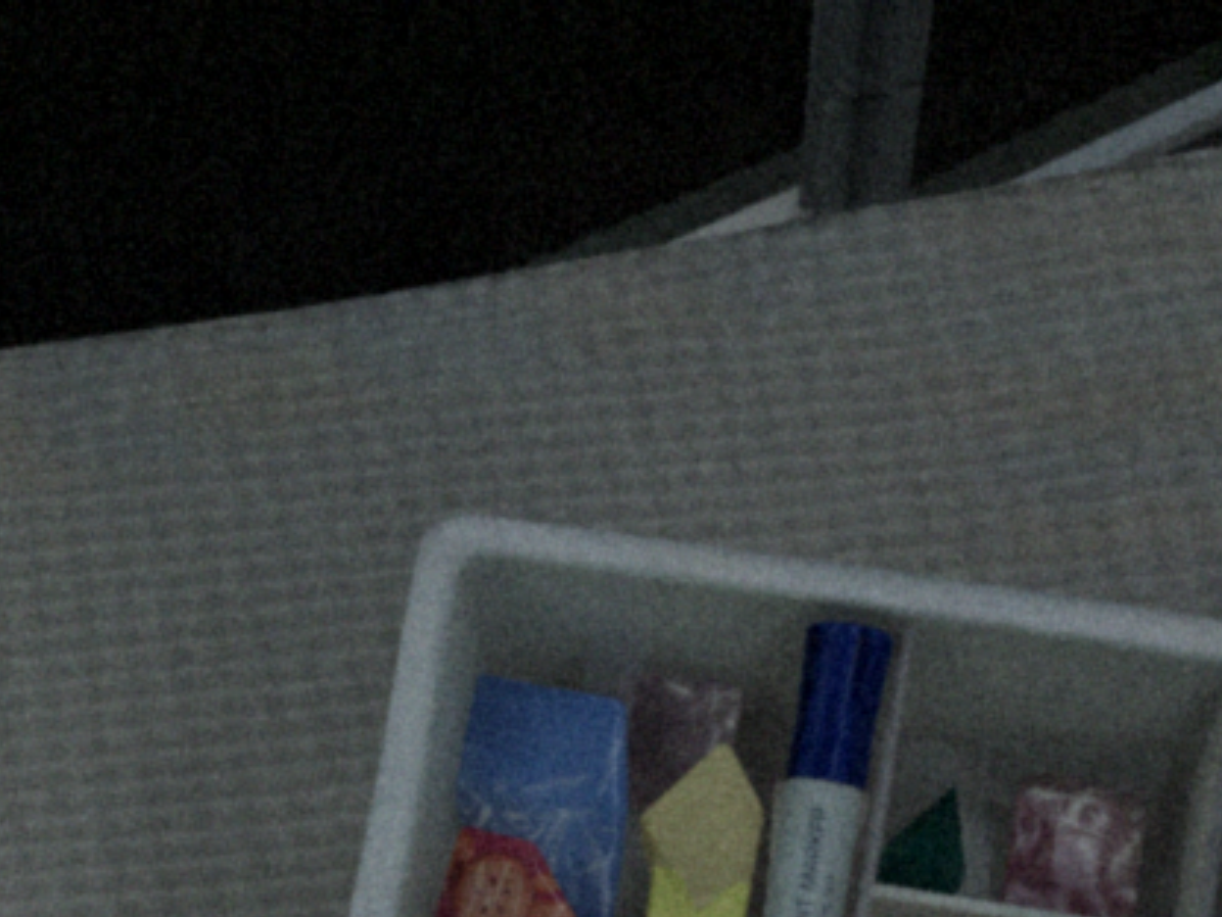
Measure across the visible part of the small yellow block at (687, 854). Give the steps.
Real span ≈ 2.1 cm
Edges: (643, 847), (754, 866)
Apparent span = √((754 − 643)² + (866 − 847)²) = 113 px
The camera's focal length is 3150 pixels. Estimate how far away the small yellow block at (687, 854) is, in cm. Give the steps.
Depth = focal length × real span ÷ apparent span = 3150 × 2.1 ÷ 113 = 58.5 cm
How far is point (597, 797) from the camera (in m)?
0.594
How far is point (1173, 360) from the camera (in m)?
0.853
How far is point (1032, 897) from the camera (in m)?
0.589
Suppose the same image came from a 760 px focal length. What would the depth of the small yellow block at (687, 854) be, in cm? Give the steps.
Depth = focal length × real span ÷ apparent span = 760 × 2.1 ÷ 113 = 14.1 cm
